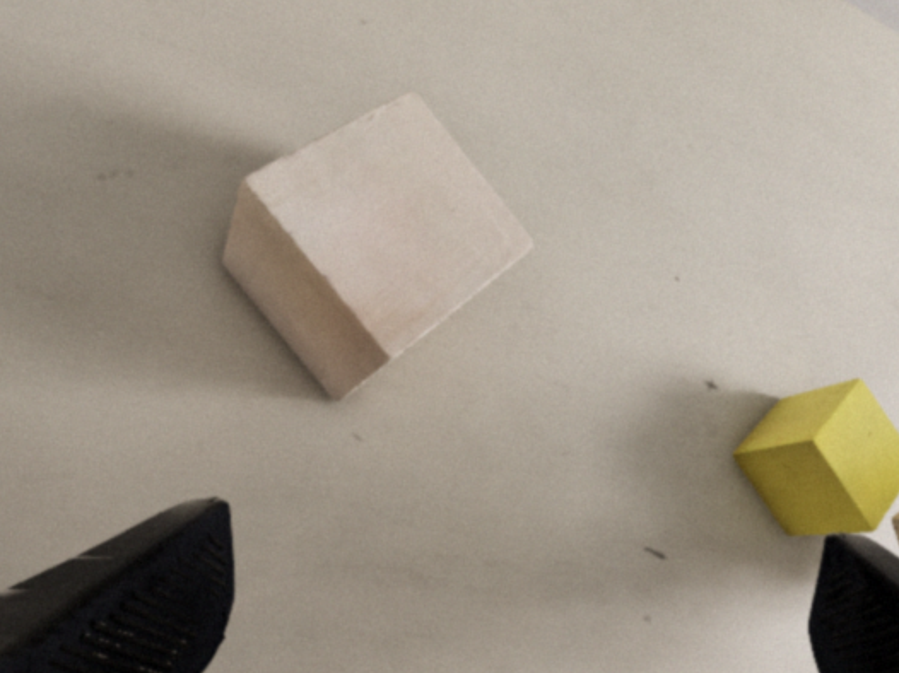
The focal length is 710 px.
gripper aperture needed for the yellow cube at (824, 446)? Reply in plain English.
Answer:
The yellow cube at (824, 446): about 8.3 centimeters.
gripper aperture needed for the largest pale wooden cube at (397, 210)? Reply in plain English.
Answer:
The largest pale wooden cube at (397, 210): about 10.8 centimeters.
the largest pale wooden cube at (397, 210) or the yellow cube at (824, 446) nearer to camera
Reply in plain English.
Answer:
The largest pale wooden cube is nearer the lens.
